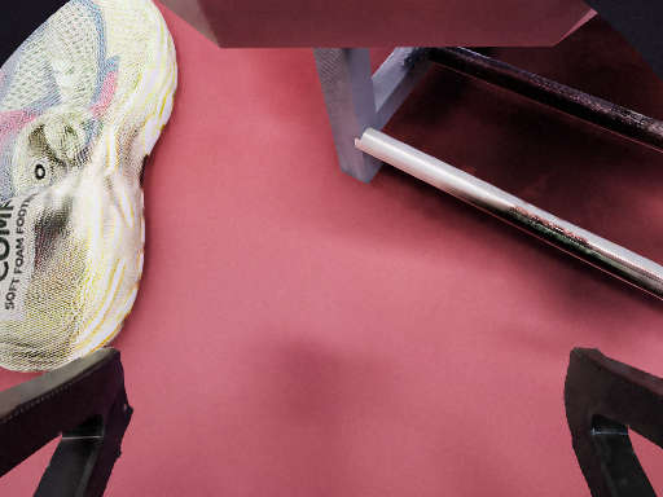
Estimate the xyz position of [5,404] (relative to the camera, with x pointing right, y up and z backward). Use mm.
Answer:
(-46, -22, -79)

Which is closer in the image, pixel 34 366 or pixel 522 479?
pixel 522 479

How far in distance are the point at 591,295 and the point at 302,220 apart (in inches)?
5.40

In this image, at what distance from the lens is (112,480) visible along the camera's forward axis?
0.236m

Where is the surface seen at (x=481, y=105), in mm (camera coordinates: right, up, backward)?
(79, 76, -297)

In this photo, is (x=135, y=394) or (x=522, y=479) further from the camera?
(x=135, y=394)

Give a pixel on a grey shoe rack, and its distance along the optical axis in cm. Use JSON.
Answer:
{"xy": [347, 70], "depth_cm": 21.6}

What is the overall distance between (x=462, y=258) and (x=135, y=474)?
0.563ft

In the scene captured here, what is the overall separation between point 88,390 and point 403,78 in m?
0.208

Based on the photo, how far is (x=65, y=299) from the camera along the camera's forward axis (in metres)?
0.240

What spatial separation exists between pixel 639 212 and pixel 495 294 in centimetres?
7.8

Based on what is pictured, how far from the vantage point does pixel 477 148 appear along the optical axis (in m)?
0.286

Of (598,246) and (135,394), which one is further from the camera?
(135,394)

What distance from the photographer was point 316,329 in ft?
0.833

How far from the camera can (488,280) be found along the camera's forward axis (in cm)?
25.3

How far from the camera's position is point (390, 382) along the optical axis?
0.782 ft

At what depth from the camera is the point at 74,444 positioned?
4.01 inches

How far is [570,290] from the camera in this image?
245mm
